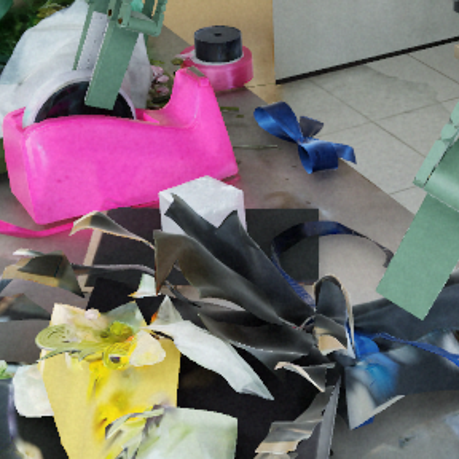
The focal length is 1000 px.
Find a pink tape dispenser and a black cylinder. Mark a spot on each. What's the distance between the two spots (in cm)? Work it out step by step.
Pink tape dispenser: pixel (102, 164), depth ≈ 82.8 cm
Black cylinder: pixel (209, 39), depth ≈ 106.5 cm
Offset across the image ≈ 15.9 cm
Depth offset = 106.5 - 82.8 = 23.7 cm
Distance = √(offset across the image² + depth offset²) = √(15.9² + 23.7²) = 28.5 cm
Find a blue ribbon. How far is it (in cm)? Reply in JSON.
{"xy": [321, 158], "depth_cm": 89.9}
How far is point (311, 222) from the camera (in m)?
0.816
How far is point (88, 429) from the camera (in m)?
0.531
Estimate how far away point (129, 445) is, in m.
0.482
